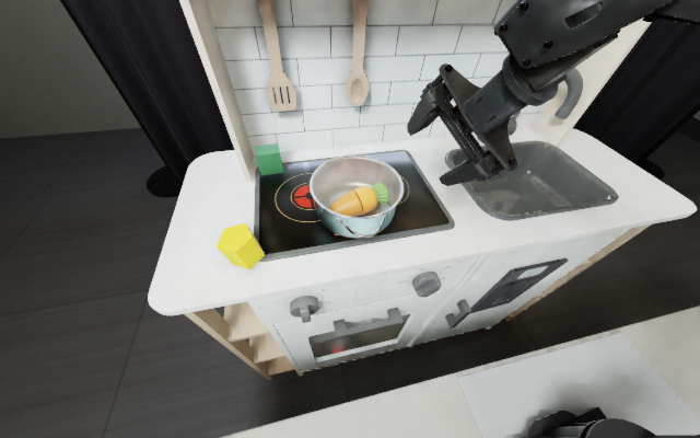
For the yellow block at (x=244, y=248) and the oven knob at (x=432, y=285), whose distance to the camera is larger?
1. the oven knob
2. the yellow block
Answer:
1
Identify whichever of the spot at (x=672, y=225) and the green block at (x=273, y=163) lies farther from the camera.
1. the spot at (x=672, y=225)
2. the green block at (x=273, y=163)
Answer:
1
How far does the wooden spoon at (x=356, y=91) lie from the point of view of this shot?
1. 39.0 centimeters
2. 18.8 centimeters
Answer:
1
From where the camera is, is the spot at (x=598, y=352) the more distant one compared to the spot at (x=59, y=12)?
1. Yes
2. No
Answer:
2
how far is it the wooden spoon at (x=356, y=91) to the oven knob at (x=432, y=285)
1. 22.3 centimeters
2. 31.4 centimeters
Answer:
2
